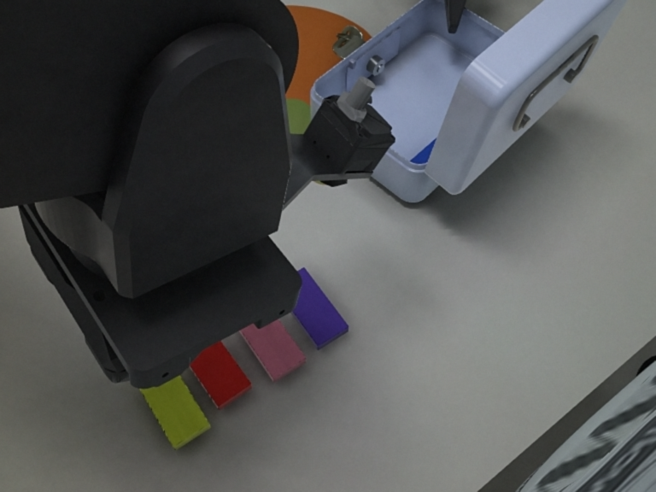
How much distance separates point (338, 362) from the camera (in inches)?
14.84

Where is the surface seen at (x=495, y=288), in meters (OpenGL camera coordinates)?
(0.096, -0.024, -0.401)

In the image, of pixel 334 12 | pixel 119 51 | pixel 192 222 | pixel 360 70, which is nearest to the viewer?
pixel 119 51

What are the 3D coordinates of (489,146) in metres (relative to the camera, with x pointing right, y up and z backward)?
(0.082, 0.051, -0.358)

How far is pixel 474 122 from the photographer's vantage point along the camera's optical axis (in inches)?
12.98

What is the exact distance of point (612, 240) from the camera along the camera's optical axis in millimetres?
418

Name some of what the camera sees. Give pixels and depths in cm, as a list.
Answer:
- yellow domino [176, 414]: 35.4 cm
- purple domino [315, 308]: 38.6 cm

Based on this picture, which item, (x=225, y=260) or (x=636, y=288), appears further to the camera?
(x=636, y=288)

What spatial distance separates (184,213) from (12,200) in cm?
4.4

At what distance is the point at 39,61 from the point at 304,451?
26.1 centimetres

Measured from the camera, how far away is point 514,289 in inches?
15.78

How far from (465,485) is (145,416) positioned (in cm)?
16.4

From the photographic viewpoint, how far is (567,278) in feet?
1.329

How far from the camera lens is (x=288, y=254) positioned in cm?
41.1

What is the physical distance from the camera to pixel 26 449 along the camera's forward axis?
0.352m

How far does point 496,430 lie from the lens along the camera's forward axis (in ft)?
1.179

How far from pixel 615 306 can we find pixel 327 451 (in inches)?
7.14

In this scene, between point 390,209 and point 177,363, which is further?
point 390,209
